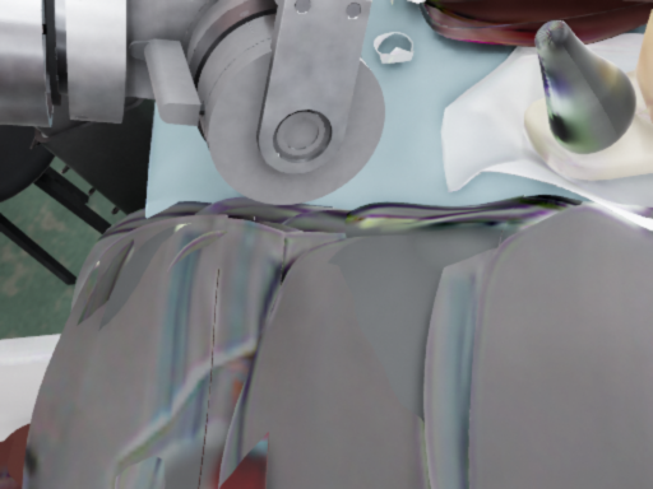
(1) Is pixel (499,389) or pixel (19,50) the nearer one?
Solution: pixel (19,50)
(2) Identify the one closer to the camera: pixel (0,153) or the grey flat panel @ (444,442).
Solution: the grey flat panel @ (444,442)
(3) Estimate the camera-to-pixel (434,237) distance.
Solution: approximately 0.469 m
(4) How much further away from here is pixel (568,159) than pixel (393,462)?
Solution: approximately 0.073 m
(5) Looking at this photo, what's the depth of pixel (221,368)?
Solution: approximately 0.464 m
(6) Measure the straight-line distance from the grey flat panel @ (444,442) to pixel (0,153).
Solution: approximately 1.091 m
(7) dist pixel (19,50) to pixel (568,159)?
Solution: approximately 0.416 m
